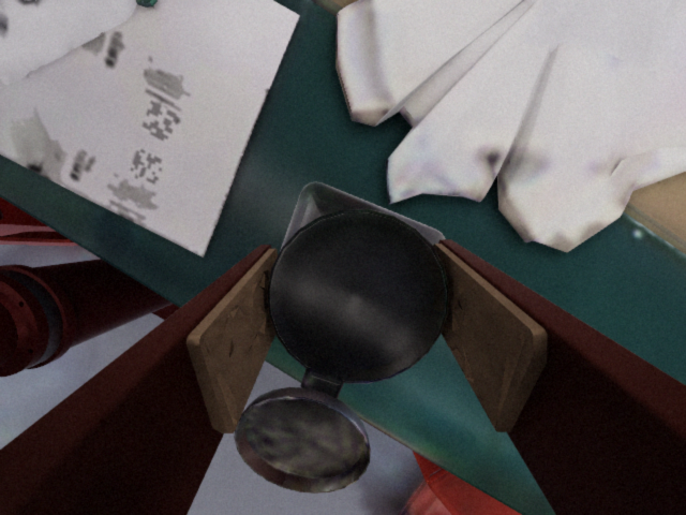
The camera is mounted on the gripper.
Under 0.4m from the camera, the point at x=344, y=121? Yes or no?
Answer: Yes
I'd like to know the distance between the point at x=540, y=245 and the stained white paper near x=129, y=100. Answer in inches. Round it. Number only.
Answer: 13
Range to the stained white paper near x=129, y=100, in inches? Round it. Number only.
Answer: 7
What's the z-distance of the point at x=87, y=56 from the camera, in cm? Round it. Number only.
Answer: 17
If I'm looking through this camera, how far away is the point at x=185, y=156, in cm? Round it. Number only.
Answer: 17
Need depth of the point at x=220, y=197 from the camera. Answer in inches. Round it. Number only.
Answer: 7
